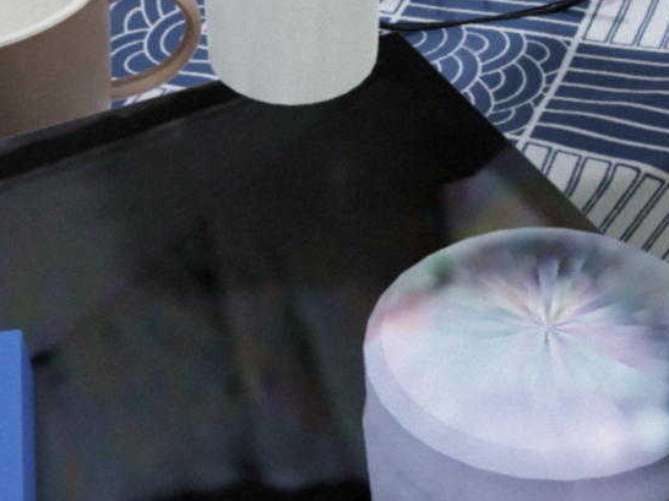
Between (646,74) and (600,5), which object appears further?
(600,5)

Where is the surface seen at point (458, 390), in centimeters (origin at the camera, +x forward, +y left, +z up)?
(20.5, -1.9, -2.2)

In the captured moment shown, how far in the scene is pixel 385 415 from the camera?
20.8cm

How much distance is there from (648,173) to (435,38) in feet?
0.386

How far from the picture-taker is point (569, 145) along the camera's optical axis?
458 mm

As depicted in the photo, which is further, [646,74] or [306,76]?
[646,74]

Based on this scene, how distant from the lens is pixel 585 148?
0.456 metres

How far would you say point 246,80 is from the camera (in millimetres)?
311

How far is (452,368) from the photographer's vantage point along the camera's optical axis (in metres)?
0.209

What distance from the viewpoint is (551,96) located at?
0.486m

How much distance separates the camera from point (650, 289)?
0.723ft

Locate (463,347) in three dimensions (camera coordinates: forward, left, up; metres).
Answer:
(0.212, -0.021, -0.016)

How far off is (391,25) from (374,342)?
327mm

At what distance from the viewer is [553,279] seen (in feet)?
0.735

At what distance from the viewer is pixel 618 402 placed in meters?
0.201

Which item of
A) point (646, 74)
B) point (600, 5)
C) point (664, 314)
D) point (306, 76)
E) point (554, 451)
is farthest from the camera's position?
point (600, 5)

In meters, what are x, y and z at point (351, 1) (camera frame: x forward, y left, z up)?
(0.297, -0.004, 0.056)

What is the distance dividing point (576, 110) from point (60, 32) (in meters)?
0.182

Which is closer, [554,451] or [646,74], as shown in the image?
[554,451]

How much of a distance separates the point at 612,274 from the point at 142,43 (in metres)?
0.353

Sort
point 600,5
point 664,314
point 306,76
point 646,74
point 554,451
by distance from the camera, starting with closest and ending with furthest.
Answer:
point 554,451, point 664,314, point 306,76, point 646,74, point 600,5

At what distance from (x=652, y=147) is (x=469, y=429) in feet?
0.915

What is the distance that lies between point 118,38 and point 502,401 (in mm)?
377
